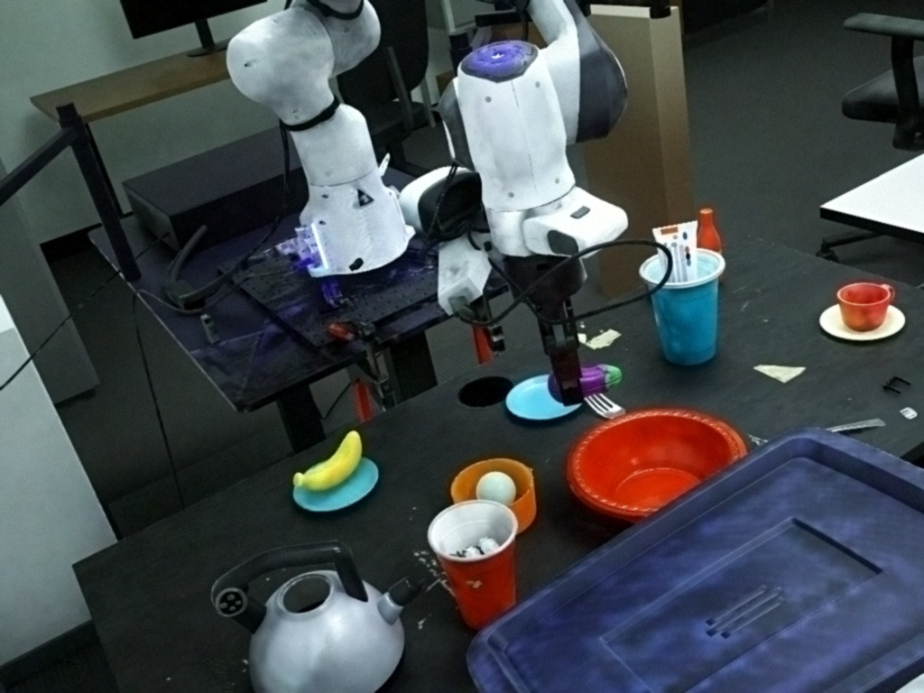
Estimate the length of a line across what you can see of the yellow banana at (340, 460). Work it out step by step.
Physical size: about 8.2 cm
Opposite edges: (306, 487), (361, 444)
Size in pixels = sqrt((361 - 306)^2 + (487 - 444)^2) = 70 px
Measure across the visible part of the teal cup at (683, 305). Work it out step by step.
Physical size: about 7.8 cm
Opposite edges: (652, 302), (717, 309)
Size in pixels = sqrt((717 - 652)^2 + (309 - 302)^2) = 65 px
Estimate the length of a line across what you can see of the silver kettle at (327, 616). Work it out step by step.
Physical size: about 14.7 cm
Opposite edges: (224, 616), (398, 616)
Size in pixels = 398 - 224 = 174 px
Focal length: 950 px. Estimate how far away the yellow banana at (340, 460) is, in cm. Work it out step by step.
Depth = focal length * physical size / size in pixels = 950 * 8.2 / 70 = 111.3 cm
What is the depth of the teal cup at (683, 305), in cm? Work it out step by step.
Depth = focal length * physical size / size in pixels = 950 * 7.8 / 65 = 114.0 cm
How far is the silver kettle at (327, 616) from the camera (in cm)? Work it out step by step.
Depth = focal length * physical size / size in pixels = 950 * 14.7 / 174 = 80.3 cm
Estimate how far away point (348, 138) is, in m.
1.39
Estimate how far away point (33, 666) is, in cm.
200.8
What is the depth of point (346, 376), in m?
2.89
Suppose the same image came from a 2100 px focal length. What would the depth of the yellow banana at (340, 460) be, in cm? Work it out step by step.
Depth = focal length * physical size / size in pixels = 2100 * 8.2 / 70 = 246.0 cm
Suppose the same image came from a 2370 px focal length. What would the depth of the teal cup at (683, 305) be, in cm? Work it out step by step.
Depth = focal length * physical size / size in pixels = 2370 * 7.8 / 65 = 284.4 cm
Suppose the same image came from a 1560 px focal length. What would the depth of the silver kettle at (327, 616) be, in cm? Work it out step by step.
Depth = focal length * physical size / size in pixels = 1560 * 14.7 / 174 = 131.8 cm
